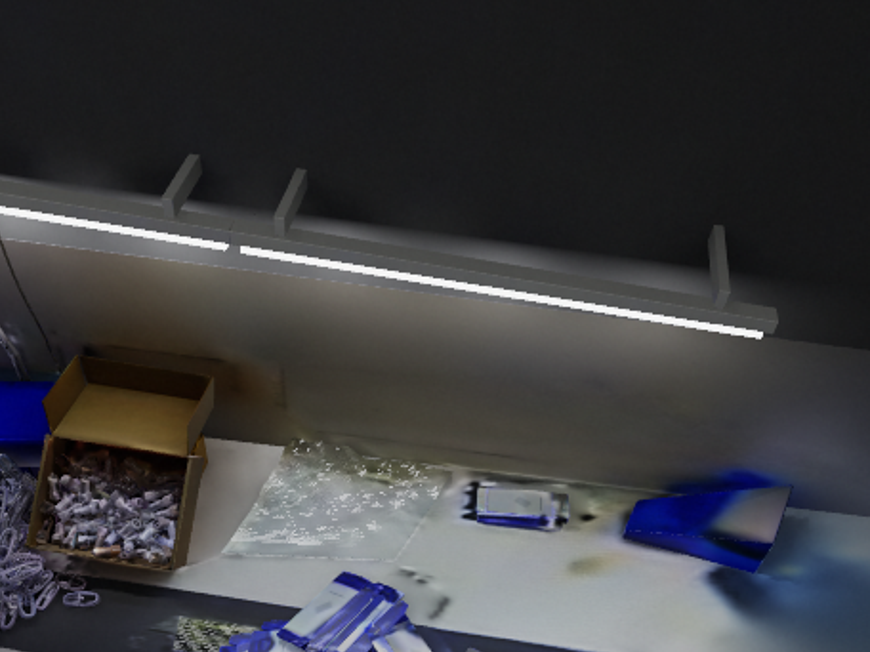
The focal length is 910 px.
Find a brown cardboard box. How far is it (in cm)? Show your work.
Position in the image: (63, 395)
Opposite edges: (42, 450), (201, 474)
Span in pixels = sqrt((201 - 42)^2 + (474 - 450)^2) = 161 px
Real span ≈ 33.6 cm
Depth = focal length * real span / span in pixels = 910 * 33.6 / 161 = 189.9 cm
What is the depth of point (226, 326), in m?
2.026
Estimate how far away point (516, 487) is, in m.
2.324
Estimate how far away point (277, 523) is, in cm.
215.4
